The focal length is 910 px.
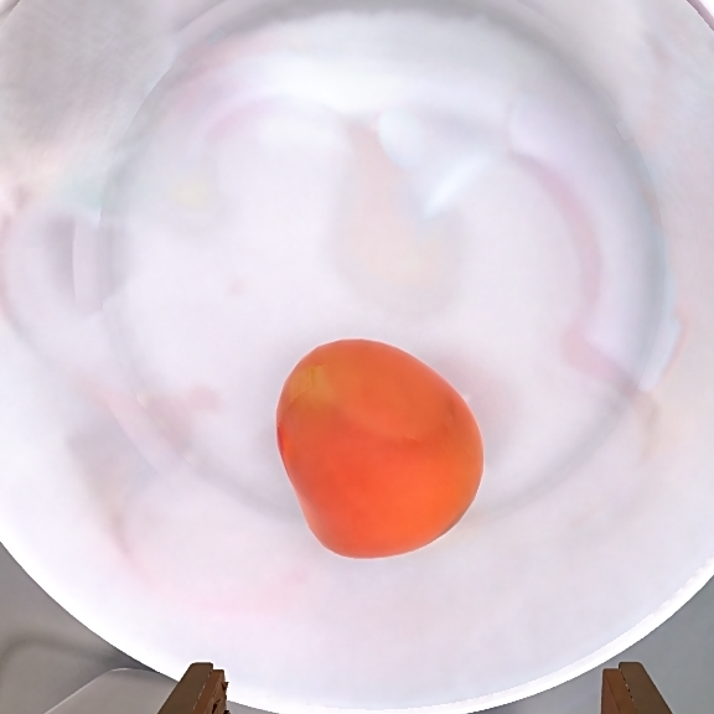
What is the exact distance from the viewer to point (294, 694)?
217 mm

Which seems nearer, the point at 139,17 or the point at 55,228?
the point at 139,17

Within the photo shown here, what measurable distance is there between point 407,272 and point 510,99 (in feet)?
0.18

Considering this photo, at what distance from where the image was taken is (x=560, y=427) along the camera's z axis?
0.27m

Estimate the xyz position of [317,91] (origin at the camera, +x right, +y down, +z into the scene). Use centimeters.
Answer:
(-1.0, -7.1, 24.8)

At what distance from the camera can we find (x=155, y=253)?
26.3 cm

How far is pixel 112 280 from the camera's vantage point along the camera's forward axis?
265 millimetres

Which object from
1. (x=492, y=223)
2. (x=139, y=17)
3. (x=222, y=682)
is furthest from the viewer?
(x=492, y=223)

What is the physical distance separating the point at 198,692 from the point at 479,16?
0.18m

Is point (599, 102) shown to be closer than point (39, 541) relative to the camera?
No

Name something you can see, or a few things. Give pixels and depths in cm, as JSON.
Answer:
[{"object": "white round bowl", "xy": [77, 175], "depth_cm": 23.7}, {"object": "tomato", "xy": [353, 435], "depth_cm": 21.2}]

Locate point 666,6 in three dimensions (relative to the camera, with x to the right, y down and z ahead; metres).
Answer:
(0.059, -0.067, 0.173)

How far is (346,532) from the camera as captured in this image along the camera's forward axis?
225 millimetres

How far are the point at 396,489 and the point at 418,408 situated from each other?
20 millimetres

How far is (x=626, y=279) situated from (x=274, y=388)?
10.6 centimetres

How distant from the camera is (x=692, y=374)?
8.99 inches

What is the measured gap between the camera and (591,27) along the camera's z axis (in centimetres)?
20.8

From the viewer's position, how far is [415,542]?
230mm
